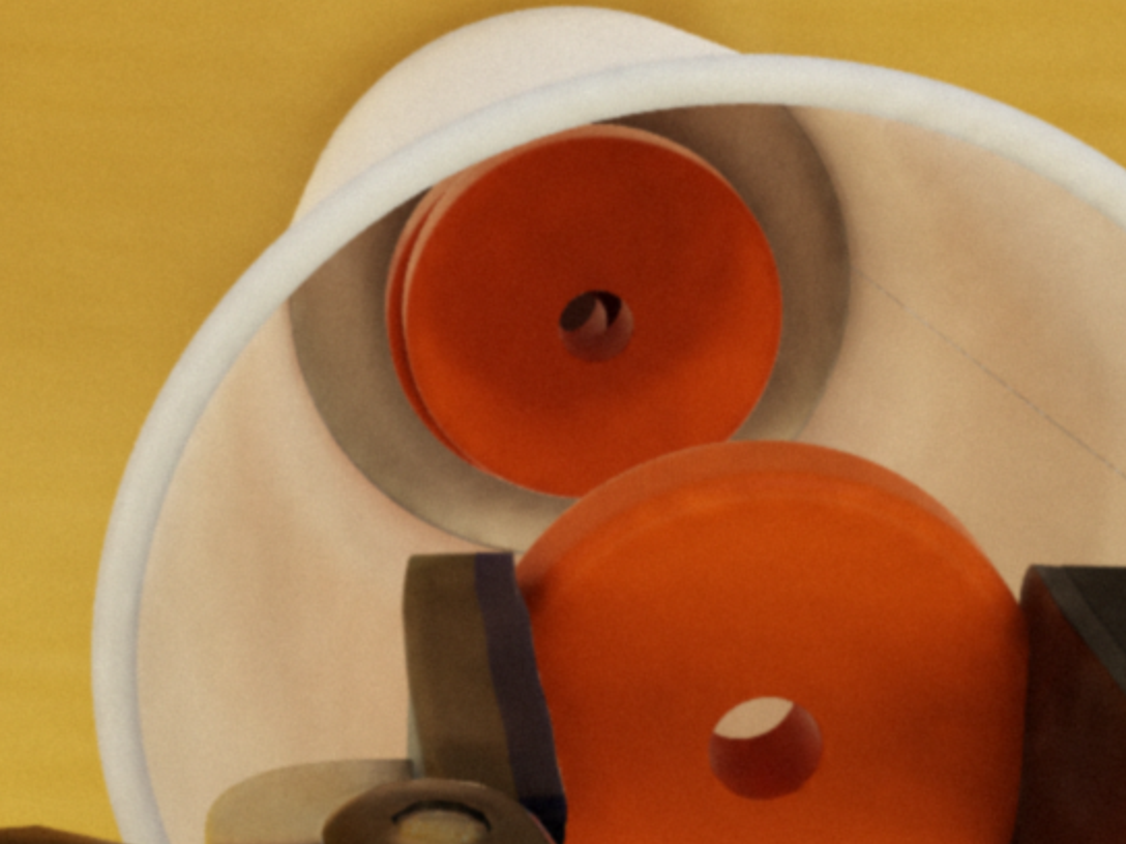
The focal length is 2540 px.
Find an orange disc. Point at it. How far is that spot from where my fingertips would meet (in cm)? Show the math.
Where the fingertips would meet: at (753, 680), depth ≈ 17.2 cm
Orange disc: at (605, 176), depth ≈ 24.9 cm
Forward = object depth - fingertip depth = 24.9 - 17.2 = 7.7 cm
Right of the fingertips ≈ -0.2 cm
Down from the fingertips ≈ -4.0 cm
Straight-line distance = √(forward² + right² + down²) = √(7.7² + (-0.2)² + (-4.0)²) = 8.7 cm
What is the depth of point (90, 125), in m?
0.27
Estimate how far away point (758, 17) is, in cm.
27.2
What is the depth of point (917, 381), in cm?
25.3
